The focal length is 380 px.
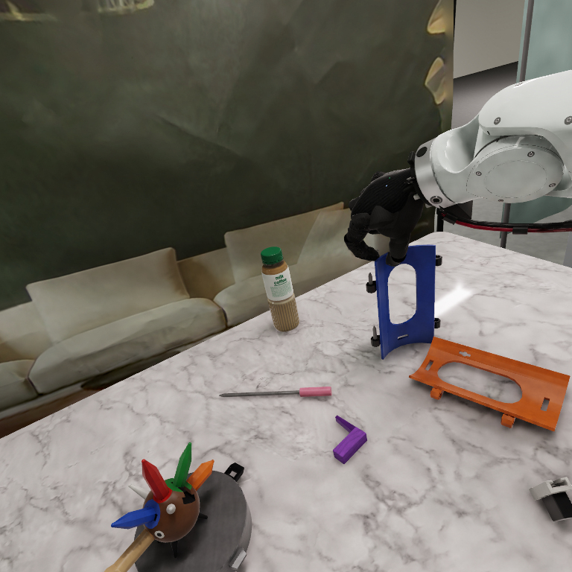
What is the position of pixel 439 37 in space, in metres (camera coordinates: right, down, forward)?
(0.372, -0.600, 0.918)

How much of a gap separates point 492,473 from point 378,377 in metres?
0.202

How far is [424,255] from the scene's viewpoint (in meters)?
0.578

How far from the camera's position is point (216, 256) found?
94.4 centimetres

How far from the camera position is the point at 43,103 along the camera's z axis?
670 millimetres

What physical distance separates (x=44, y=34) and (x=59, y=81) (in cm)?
6.9

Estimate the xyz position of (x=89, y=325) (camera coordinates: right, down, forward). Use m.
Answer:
(-0.455, 0.092, 0.877)

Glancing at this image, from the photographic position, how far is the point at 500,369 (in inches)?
22.19

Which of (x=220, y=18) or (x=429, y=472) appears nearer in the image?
(x=429, y=472)

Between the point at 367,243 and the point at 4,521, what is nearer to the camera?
the point at 4,521

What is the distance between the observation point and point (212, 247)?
3.042ft

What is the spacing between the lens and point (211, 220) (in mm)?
886

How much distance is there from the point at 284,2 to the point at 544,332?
2.538 ft

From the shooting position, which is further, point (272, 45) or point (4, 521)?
point (272, 45)

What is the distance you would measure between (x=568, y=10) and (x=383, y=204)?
1.621 metres

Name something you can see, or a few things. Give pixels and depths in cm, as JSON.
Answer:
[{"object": "red spike", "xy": [160, 485], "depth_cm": 38.3}, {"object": "blue curved panel", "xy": [421, 253], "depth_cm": 57.9}, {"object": "pink-handled metal rod", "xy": [324, 390], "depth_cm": 59.1}, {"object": "purple l-shaped block", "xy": [357, 440], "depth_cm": 50.2}, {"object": "brown spiky toy", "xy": [172, 528], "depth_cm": 38.1}, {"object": "green-capped drink container", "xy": [271, 271], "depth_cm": 69.6}]

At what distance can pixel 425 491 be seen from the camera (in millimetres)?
447

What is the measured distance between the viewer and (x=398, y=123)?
97.1 centimetres
